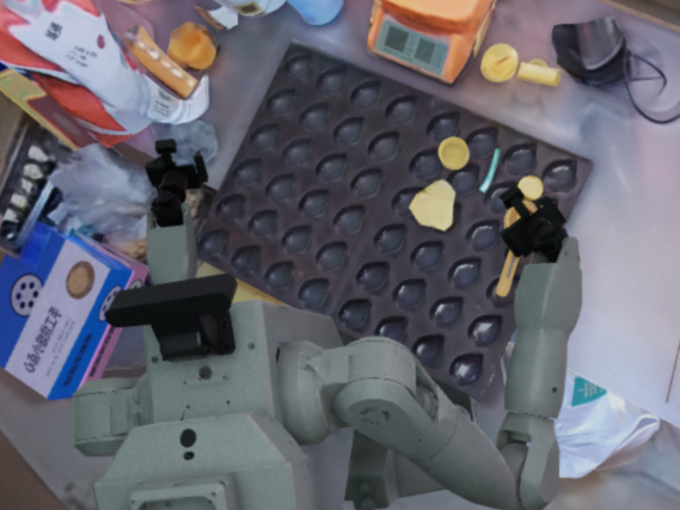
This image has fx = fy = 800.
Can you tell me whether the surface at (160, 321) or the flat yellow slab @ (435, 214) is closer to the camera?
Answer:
The surface at (160, 321)
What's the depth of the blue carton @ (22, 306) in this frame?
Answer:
2.25 meters
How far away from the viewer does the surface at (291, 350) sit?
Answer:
1.19 meters
